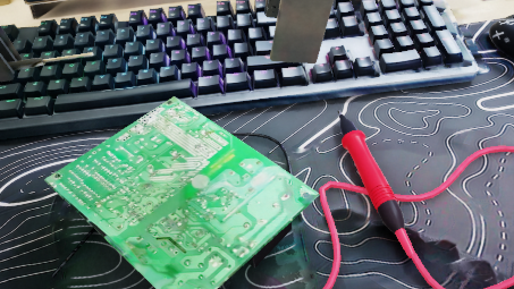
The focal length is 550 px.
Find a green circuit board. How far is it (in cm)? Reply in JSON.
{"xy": [213, 212], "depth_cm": 34.2}
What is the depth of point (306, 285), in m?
0.356
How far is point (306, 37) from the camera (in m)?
0.290
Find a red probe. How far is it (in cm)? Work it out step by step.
Pixel: (375, 185)
Endpoints: (365, 188), (385, 178)
Size in the image = sqrt((385 - 365)^2 + (188 - 178)^2) = 22 px
Real size: about 1.7 cm
Depth = focal length * real size / size in the image = 550 * 1.7 / 22 = 42.5 cm
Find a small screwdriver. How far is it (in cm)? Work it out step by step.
Pixel: (14, 65)
Endpoints: (10, 66), (92, 52)
Size in the image = sqrt((92 - 10)^2 + (66 - 52)^2) = 83 px
Real size: about 5.7 cm
Depth = focal length * real size / size in the image = 550 * 5.7 / 83 = 37.8 cm
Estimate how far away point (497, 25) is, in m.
0.523
